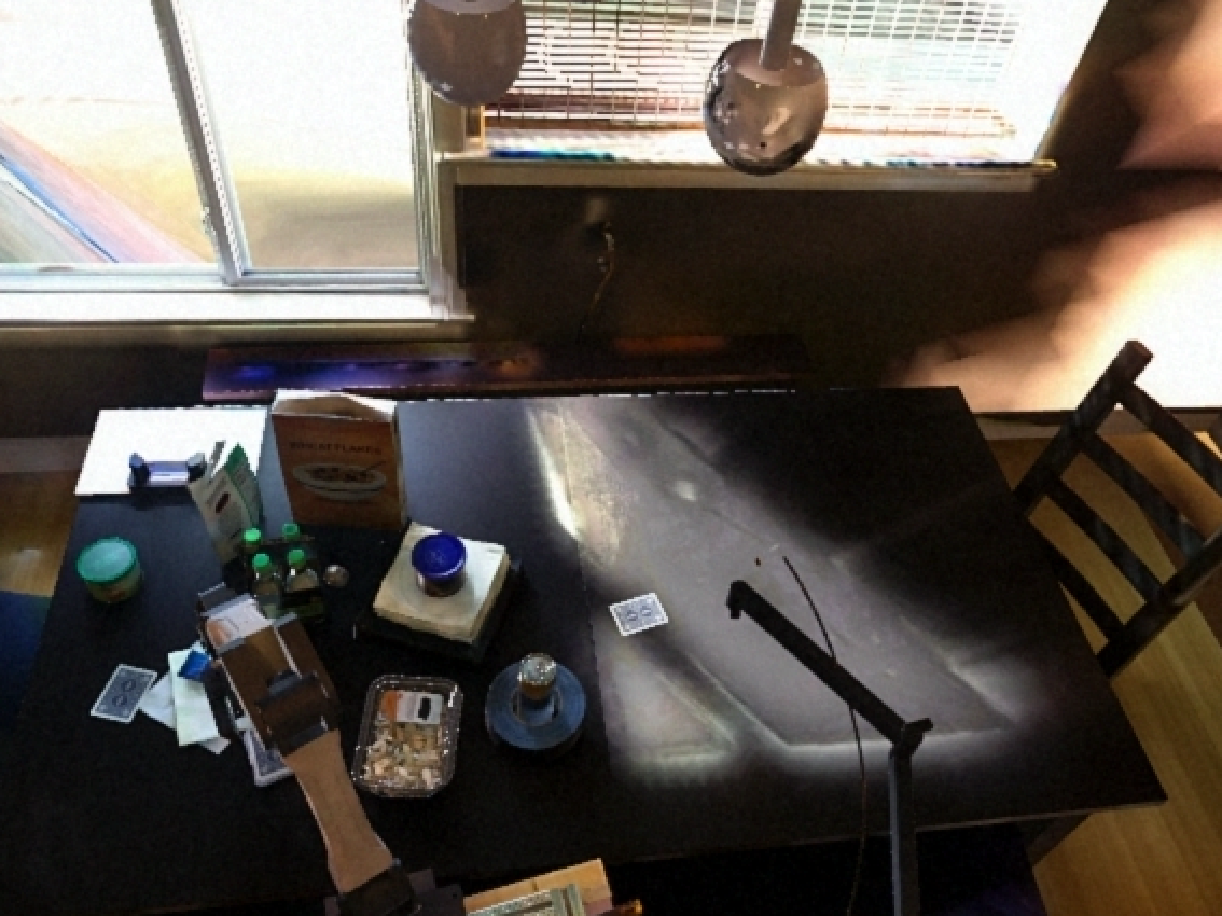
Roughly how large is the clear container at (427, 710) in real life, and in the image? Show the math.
Actual size ≈ 16.4 cm
Edges: (400, 786), (414, 681)
Apparent size = √((414 − 400)² + (786 − 681)²) = 106 px
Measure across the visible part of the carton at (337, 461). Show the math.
Actual size ≈ 20.1 cm
Edges: (280, 461), (403, 461)
Apparent size = 403 − 280 = 123 px
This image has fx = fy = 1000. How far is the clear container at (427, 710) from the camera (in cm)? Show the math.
Depth = focal length × actual size / apparent size = 1000 × 16.4 / 106 = 154.7 cm
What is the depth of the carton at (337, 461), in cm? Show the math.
Depth = focal length × actual size / apparent size = 1000 × 20.1 / 123 = 163.4 cm
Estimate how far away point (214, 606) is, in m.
1.361
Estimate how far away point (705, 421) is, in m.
2.083
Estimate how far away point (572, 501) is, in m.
1.899
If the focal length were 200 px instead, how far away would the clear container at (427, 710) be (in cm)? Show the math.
Depth = focal length × actual size / apparent size = 200 × 16.4 / 106 = 30.9 cm
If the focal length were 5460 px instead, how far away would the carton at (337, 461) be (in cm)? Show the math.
Depth = focal length × actual size / apparent size = 5460 × 20.1 / 123 = 892.2 cm
